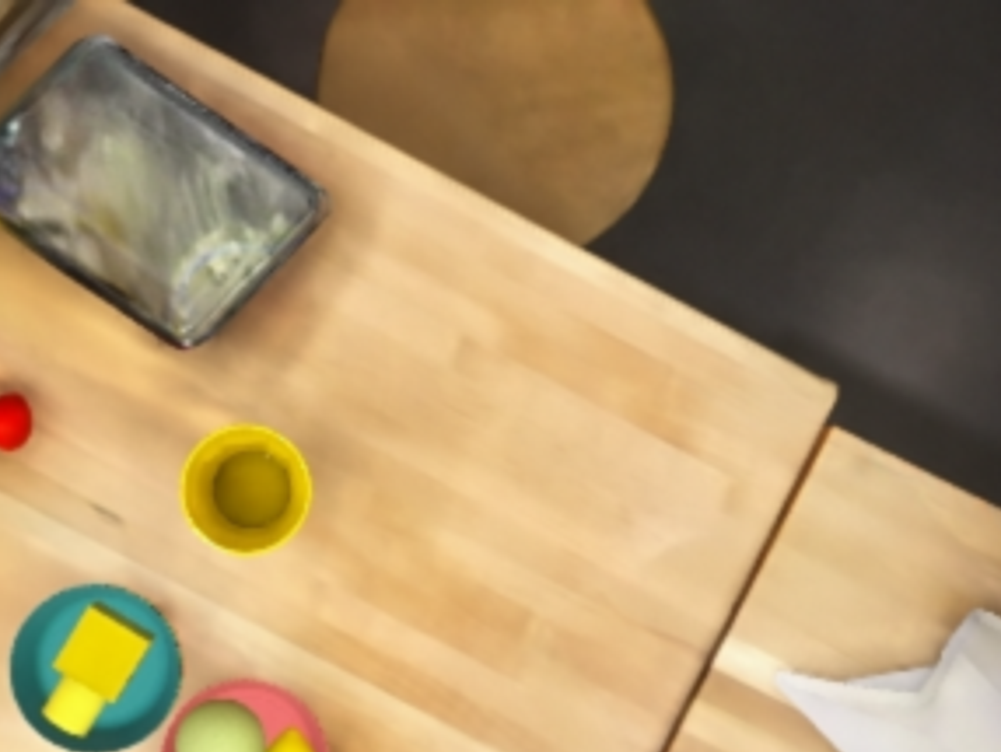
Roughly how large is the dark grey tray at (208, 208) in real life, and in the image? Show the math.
Actual size ≈ 21.2 cm
Edge pixels: (21, 104), (266, 279)
Apparent size = √((266 - 21)² + (279 - 104)²) = 301 px
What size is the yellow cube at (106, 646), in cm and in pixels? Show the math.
Actual size ≈ 5.7 cm
Edge pixels: (83, 685), (125, 615)
Apparent size = √((125 - 83)² + (685 - 615)²) = 82 px
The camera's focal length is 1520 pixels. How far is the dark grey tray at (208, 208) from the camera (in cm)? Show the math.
Depth = focal length · actual size / apparent size = 1520 · 21.2 / 301 = 107.1 cm
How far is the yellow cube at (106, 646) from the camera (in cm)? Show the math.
Depth = focal length · actual size / apparent size = 1520 · 5.7 / 82 = 105.7 cm
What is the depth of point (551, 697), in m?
1.13
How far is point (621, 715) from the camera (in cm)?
113.3
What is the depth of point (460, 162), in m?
1.44
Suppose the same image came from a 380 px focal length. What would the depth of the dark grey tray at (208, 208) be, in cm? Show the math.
Depth = focal length · actual size / apparent size = 380 · 21.2 / 301 = 26.8 cm
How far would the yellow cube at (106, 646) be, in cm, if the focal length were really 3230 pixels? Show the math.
Depth = focal length · actual size / apparent size = 3230 · 5.7 / 82 = 224.5 cm
